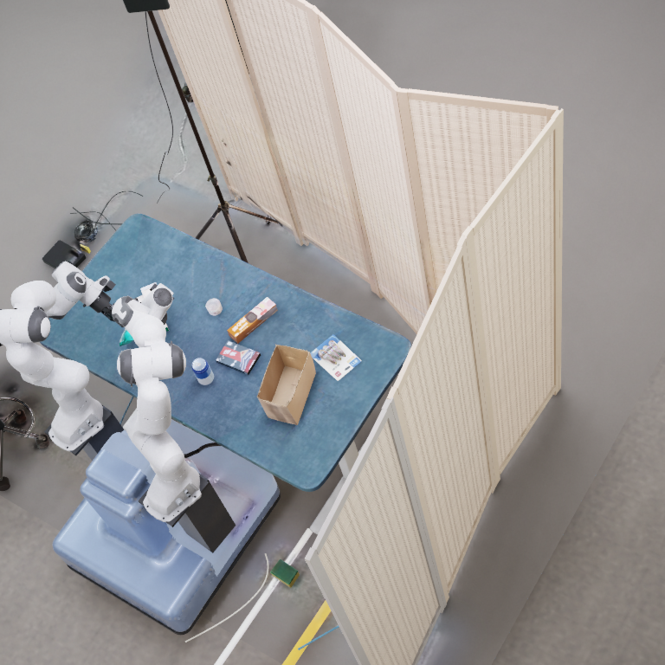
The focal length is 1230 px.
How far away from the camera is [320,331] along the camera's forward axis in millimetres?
4677

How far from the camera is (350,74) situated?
4.21 m

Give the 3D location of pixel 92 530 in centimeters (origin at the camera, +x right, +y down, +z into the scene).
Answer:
(-95.6, 78.7, 489.5)

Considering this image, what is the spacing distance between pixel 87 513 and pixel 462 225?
189.7 cm

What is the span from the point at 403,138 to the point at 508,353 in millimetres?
886

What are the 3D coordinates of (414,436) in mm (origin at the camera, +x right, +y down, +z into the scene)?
(246, 314, 3700)

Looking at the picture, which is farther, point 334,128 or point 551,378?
point 551,378

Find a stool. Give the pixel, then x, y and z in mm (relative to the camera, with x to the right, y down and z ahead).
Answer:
(43, 439), at (-1280, 474, 5450)

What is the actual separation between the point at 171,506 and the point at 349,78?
63.78 inches

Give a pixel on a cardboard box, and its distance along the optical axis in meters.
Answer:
[283, 385], 4.577 meters

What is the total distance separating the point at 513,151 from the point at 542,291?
64.5 centimetres

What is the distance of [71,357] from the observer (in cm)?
480.4

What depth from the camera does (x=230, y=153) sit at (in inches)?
221.22

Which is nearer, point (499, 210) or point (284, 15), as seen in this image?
point (499, 210)

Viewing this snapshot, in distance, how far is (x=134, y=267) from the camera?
498.0cm

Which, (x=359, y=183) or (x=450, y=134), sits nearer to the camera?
(x=450, y=134)

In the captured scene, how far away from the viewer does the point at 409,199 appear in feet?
14.52

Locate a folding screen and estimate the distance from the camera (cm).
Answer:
[485, 290], 394.0 cm

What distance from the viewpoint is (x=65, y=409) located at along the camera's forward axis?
4.50 meters

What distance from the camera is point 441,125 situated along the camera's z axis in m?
4.00

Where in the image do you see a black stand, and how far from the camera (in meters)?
[130,9], 4.459 meters
